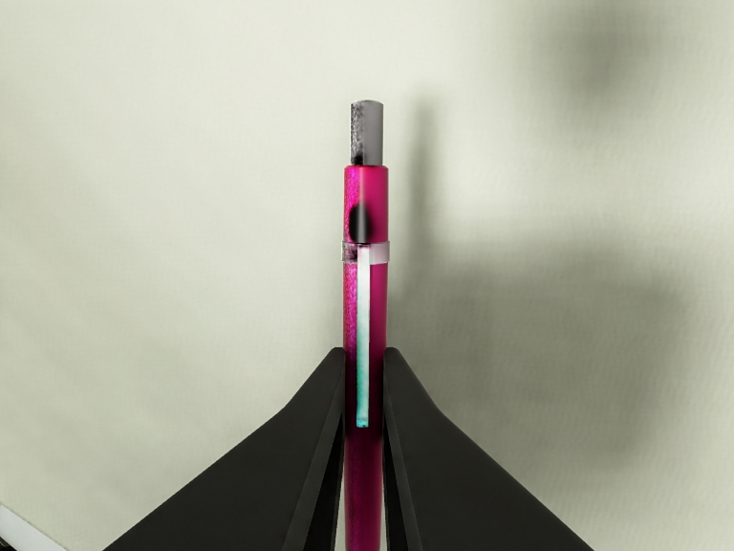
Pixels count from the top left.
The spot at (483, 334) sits 15.4 cm from the camera.
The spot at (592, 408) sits 15.7 cm from the camera.
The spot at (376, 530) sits 11.7 cm from the camera.
